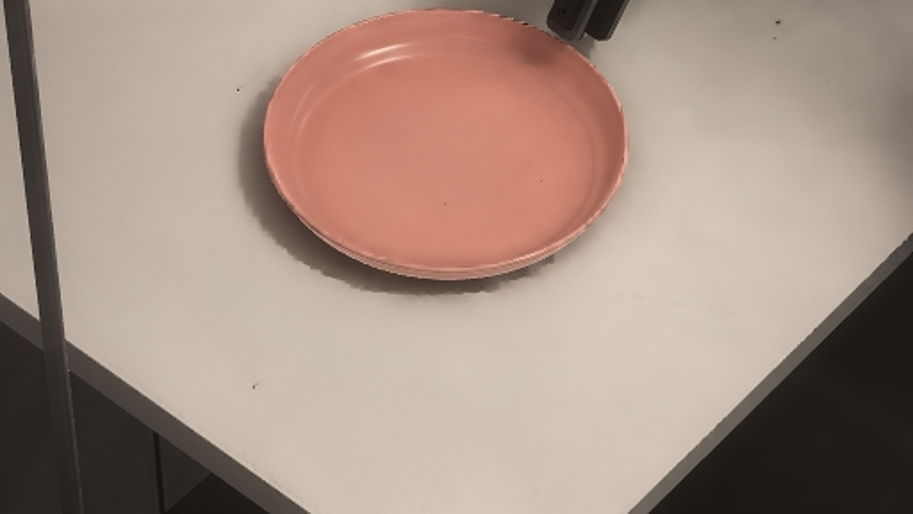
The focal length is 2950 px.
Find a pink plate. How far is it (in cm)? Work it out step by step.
Pixel: (512, 152)
Opposite edges: (262, 144), (629, 144)
Span in the image = 629 - 262 = 367 px
True span: about 20.1 cm
Distance = focal length * true span / span in the image = 2950 * 20.1 / 367 = 161.6 cm
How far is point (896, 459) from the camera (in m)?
2.459
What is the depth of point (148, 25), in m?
1.697
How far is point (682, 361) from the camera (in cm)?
154.0
